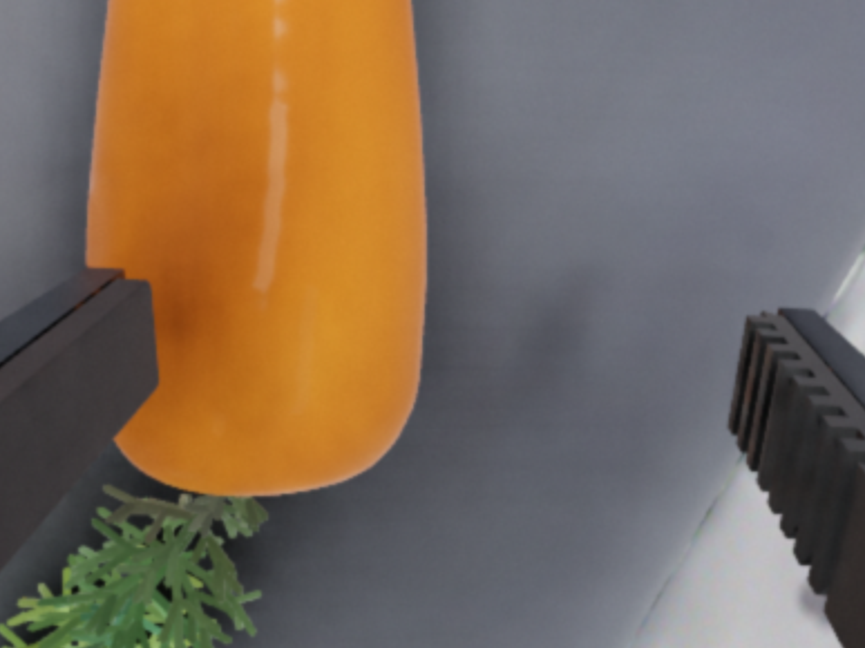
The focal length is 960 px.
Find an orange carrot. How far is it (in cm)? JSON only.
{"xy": [284, 54], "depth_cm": 10.3}
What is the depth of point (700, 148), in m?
0.16
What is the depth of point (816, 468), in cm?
7.3
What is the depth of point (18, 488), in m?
0.07
